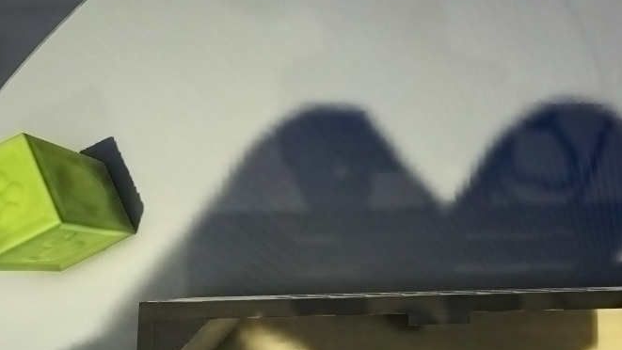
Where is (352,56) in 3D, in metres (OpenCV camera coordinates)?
(0.034, -0.078, 0.274)

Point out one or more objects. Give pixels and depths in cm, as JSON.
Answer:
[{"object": "light green cube", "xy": [66, 203], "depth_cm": 24.5}]

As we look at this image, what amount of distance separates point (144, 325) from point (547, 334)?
0.217 meters

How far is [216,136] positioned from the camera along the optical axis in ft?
0.931

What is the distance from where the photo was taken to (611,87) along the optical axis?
8.72 inches

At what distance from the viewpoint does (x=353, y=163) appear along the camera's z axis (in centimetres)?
25.4

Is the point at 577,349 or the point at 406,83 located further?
the point at 406,83

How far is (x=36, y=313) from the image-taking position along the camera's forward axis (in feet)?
0.929

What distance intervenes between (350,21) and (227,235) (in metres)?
0.166

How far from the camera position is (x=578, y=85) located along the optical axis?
228 millimetres

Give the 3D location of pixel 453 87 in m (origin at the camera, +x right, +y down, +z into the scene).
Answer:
(0.098, -0.058, 0.250)

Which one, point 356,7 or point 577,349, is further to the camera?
point 356,7

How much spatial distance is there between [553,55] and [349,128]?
145 mm

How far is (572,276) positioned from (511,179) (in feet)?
0.235

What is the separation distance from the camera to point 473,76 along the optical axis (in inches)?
9.77

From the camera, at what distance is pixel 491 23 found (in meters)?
0.255

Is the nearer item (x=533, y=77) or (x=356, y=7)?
(x=533, y=77)

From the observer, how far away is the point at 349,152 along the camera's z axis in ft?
0.843
